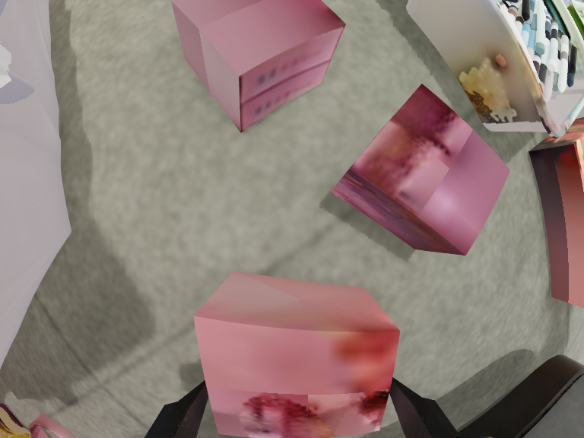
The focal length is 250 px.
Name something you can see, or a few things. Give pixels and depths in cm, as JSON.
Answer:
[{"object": "pink box", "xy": [442, 210], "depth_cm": 10.5}]

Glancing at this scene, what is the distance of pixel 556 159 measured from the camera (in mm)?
146

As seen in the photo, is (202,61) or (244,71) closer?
(244,71)

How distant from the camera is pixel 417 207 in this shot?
104mm

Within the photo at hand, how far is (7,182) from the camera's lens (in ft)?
0.225

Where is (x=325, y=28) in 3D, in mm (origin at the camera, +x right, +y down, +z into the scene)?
(17, -96, 103)

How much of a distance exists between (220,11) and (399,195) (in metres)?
0.127

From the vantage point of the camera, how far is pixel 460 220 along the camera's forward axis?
0.348 feet

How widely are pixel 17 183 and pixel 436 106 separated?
0.727 feet

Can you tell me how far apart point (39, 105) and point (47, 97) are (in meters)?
0.052

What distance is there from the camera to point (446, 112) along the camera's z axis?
0.340ft

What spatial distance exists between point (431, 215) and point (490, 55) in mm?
137

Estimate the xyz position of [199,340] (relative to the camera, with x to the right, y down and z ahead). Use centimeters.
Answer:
(-3.9, 5.1, 9.5)

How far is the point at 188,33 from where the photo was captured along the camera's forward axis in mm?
109

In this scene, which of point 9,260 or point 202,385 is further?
point 202,385

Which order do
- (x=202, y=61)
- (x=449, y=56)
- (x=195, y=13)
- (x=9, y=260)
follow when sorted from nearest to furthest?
(x=9, y=260) < (x=195, y=13) < (x=202, y=61) < (x=449, y=56)

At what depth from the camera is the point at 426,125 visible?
0.103m

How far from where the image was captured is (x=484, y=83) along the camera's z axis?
5.43 inches
